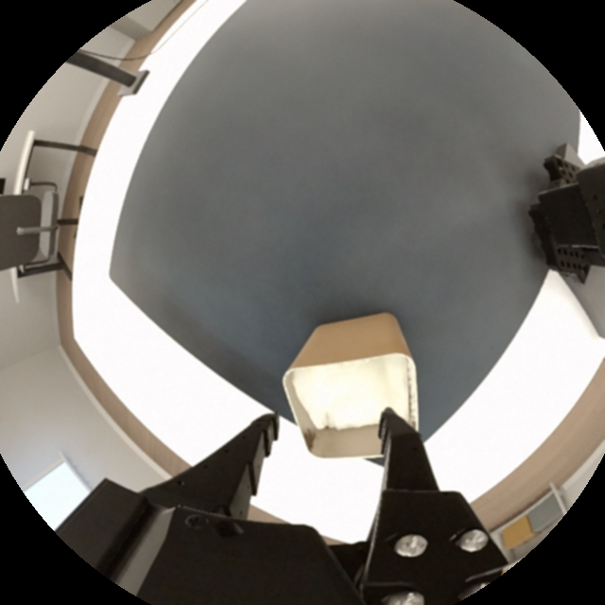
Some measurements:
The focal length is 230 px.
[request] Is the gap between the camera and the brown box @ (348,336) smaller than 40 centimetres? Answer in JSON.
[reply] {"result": true}
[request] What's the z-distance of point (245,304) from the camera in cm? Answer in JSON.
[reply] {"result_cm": 21.6}
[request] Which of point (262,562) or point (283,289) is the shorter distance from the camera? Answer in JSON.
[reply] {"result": "point (262,562)"}
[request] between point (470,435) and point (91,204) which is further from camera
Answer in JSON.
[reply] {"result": "point (91,204)"}
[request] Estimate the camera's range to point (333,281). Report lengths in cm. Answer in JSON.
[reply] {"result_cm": 19.0}
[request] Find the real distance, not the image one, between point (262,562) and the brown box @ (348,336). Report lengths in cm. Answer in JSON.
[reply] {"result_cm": 14.4}
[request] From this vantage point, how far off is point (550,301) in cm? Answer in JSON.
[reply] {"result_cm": 13.5}
